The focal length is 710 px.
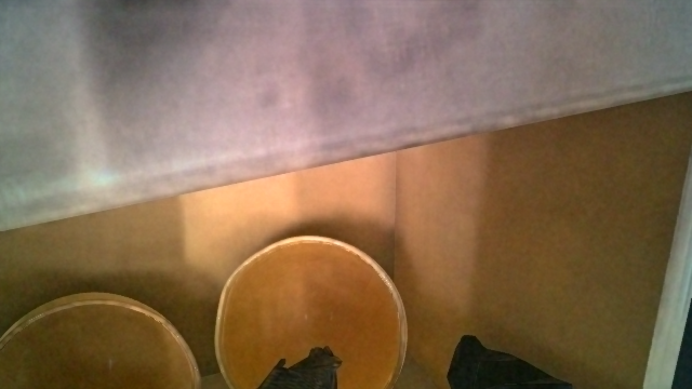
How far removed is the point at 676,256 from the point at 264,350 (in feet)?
0.329

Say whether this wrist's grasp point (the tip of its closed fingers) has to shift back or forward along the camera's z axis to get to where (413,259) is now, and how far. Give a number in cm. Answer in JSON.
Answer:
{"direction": "forward", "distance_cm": 2.8}

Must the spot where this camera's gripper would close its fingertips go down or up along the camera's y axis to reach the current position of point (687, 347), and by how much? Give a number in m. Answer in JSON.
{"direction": "down", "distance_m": 0.021}

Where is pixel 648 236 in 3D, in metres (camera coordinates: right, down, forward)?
(0.041, 0.006, 0.096)

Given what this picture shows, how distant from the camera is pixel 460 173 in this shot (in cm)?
14.2

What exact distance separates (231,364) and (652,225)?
9.3cm

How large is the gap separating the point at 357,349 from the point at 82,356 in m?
0.064

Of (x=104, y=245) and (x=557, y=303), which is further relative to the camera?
(x=104, y=245)

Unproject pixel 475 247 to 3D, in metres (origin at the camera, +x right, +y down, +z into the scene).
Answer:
(0.026, 0.011, 0.141)

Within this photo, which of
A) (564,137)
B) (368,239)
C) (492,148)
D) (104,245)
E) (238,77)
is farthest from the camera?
(368,239)

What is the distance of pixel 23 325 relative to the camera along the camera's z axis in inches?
5.06

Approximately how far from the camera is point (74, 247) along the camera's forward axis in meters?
0.151

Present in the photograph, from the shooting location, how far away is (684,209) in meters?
0.091

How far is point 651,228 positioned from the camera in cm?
9.5

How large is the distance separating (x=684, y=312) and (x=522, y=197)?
33 millimetres

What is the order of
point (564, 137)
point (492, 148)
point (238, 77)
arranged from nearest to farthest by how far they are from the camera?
point (238, 77)
point (564, 137)
point (492, 148)

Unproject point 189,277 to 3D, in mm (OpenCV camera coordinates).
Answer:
(-36, 19, 164)

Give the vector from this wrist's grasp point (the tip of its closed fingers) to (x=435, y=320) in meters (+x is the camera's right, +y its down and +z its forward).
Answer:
(0.011, -0.004, 0.022)

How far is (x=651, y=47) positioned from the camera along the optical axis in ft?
0.211

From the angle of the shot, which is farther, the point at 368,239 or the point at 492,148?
the point at 368,239

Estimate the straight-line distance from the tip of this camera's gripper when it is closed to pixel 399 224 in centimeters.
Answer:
4.2

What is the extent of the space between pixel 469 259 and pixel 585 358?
0.036 m

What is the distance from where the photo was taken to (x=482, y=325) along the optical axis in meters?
0.144

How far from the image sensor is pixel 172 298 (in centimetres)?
16.4

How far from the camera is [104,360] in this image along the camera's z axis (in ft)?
0.532

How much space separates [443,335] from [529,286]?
0.041m

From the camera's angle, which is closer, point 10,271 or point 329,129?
point 329,129
